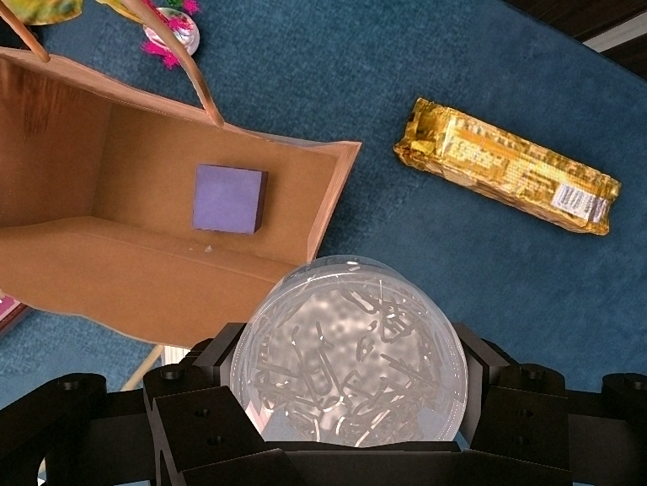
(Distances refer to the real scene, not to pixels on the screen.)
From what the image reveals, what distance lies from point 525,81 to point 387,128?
0.127m

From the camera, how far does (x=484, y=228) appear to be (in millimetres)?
470

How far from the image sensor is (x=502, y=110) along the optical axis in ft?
1.494

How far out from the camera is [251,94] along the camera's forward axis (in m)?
0.452

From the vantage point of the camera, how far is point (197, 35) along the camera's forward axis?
43.4 centimetres

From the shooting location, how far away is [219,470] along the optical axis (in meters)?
0.059

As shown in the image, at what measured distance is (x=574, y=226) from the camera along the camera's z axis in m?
0.443

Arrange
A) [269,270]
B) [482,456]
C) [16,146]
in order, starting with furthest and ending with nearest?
[269,270] > [16,146] > [482,456]

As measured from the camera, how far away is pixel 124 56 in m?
0.447

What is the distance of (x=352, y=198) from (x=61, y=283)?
27.2 cm

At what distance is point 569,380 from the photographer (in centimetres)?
49.1

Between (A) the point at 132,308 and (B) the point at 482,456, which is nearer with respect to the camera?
(B) the point at 482,456

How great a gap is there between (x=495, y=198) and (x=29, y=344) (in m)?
0.450

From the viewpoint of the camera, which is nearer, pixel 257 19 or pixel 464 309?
pixel 257 19

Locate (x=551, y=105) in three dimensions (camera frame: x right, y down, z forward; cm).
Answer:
(20.2, -12.1, 45.5)

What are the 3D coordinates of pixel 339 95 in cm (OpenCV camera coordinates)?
(1.4, -12.9, 45.3)

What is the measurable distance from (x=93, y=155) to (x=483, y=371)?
0.411 m

